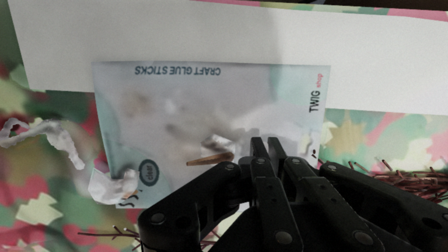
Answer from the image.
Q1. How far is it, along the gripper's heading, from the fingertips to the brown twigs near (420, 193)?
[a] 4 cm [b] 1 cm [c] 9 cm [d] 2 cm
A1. d

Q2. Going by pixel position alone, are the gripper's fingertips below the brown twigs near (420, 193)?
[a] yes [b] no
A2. b

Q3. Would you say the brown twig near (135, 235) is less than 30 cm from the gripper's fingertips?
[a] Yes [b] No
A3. a

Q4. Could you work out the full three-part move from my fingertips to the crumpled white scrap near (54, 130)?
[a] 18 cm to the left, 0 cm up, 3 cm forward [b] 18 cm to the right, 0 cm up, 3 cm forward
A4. a

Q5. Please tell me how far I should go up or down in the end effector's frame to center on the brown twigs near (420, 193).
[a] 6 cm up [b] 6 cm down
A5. b

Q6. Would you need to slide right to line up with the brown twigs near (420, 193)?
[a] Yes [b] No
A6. a

